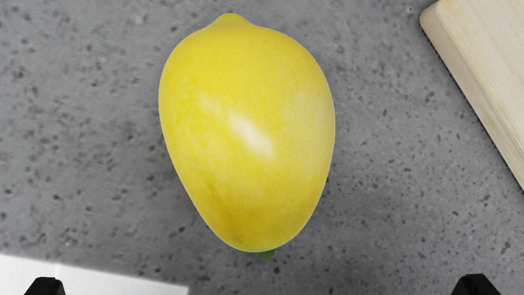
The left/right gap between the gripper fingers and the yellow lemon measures 0.5 cm right.
